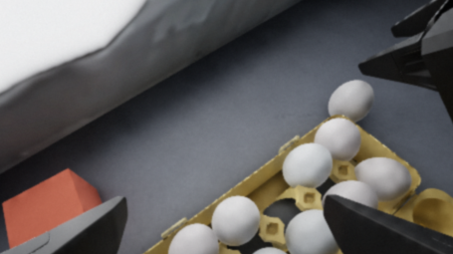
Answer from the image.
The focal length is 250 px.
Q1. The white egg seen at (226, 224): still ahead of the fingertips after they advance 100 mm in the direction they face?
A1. No

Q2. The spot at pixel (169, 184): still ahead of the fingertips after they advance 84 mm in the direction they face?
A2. Yes

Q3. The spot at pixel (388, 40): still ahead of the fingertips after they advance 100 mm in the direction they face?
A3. Yes

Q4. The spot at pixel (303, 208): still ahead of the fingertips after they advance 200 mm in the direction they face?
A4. No

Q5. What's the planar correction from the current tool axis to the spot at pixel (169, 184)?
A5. 4.4 cm to the left and 6.0 cm down

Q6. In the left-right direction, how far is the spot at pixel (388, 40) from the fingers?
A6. 25.6 cm to the right

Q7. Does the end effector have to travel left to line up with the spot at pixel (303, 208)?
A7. No

